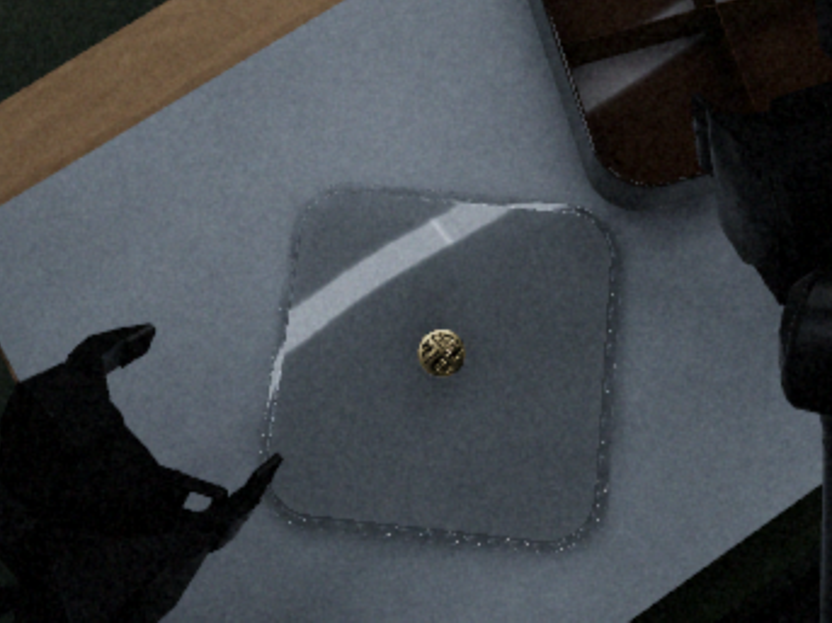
| the clear square lid distance from lens | 89.5 cm. |
| the clear square lid width estimate | 25.1 cm. |
